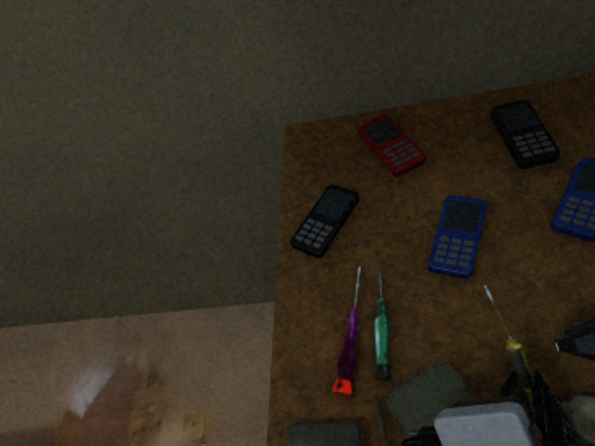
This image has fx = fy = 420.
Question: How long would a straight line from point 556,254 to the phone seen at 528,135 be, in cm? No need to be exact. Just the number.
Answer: 18

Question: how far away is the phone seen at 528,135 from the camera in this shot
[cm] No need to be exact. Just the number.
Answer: 59

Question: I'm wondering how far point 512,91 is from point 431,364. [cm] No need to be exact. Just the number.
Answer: 44

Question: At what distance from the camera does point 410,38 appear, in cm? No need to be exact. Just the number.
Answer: 65

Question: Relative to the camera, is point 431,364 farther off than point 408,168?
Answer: no

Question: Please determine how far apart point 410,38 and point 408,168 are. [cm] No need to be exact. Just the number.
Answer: 19

